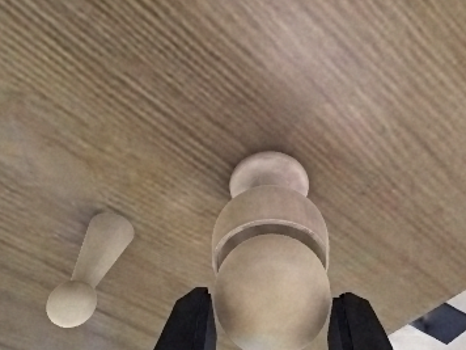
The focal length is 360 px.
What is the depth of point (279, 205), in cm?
13.4
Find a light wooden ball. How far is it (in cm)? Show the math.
Pixel: (284, 317)
Edge pixels: (229, 253), (314, 338)
Span in the image = √((314 - 229)² + (338 - 253)²) = 120 px
True span ≈ 3.8 cm
Depth = focal length × true span / span in the image = 360 × 3.8 / 120 = 11.4 cm
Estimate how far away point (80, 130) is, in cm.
17.1
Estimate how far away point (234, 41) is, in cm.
15.1
